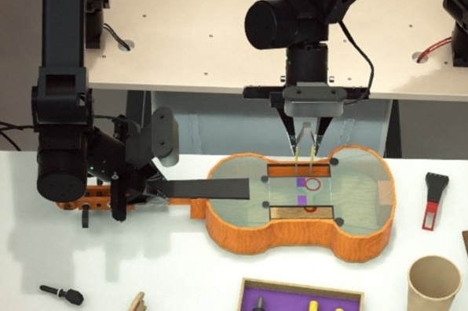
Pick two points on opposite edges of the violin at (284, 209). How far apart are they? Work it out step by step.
True size ≈ 28.4 cm
Edges: (190, 216), (396, 201)
Size in the image = √((396 − 190)² + (216 − 201)²) = 207 px
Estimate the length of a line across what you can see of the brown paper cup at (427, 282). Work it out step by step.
True size ≈ 6.9 cm
Edges: (408, 282), (461, 282)
Size in the image = 461 − 408 = 53 px
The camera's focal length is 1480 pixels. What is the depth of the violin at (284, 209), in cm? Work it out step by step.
Distance = focal length × true size ÷ size in the image = 1480 × 28.4 ÷ 207 = 203.1 cm
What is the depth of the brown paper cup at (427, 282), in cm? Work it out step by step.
Distance = focal length × true size ÷ size in the image = 1480 × 6.9 ÷ 53 = 192.7 cm
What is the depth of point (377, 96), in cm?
225.9
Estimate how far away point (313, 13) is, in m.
1.937
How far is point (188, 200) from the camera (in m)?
2.007
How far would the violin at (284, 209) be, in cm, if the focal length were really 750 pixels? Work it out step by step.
Distance = focal length × true size ÷ size in the image = 750 × 28.4 ÷ 207 = 102.9 cm
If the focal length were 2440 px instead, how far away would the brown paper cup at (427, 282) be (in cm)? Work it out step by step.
Distance = focal length × true size ÷ size in the image = 2440 × 6.9 ÷ 53 = 317.7 cm
